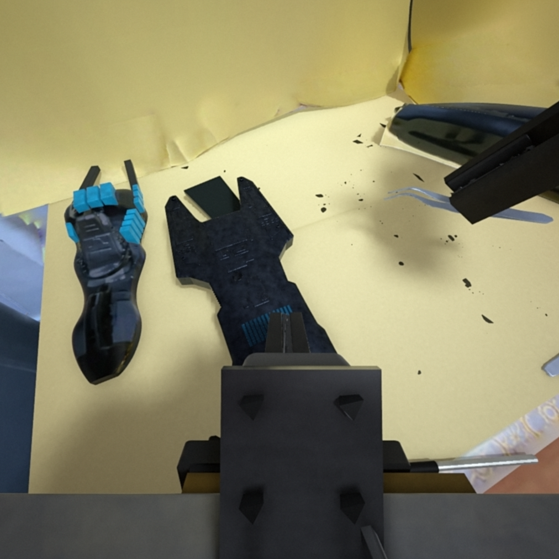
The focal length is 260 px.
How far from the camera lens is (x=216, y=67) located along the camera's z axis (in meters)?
0.32

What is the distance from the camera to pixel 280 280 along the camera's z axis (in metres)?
0.20

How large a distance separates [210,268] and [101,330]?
88mm

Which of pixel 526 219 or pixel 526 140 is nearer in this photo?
pixel 526 140

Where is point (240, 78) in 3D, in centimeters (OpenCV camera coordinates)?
(-5.1, -26.5, 33.9)

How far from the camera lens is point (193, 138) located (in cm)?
34.1

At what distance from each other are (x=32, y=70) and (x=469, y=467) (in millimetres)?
502

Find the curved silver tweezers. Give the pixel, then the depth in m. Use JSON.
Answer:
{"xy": [433, 204], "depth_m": 0.199}

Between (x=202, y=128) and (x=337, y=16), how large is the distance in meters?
0.23

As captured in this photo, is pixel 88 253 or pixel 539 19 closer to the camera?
pixel 88 253

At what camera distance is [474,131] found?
0.29 m

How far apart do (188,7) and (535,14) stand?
598 millimetres

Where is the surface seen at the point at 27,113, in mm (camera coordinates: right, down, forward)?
(-273, -179, 278)

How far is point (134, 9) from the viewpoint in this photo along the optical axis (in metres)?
0.26

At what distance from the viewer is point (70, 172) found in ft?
0.99

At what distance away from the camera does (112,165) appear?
1.029 ft

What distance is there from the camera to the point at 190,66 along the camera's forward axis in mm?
311

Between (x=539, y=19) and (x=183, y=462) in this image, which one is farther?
(x=539, y=19)
